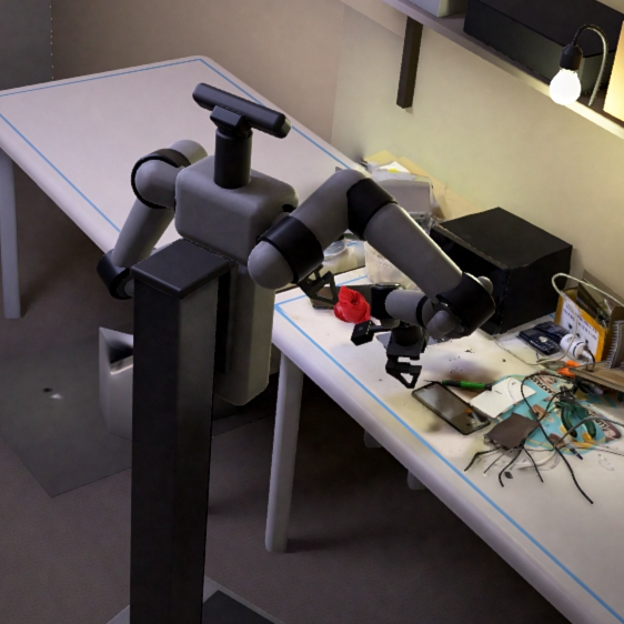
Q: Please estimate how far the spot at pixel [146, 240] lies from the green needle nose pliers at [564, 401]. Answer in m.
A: 0.9 m
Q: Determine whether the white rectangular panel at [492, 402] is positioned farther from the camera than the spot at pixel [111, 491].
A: no
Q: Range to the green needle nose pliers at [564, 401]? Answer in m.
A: 2.8 m
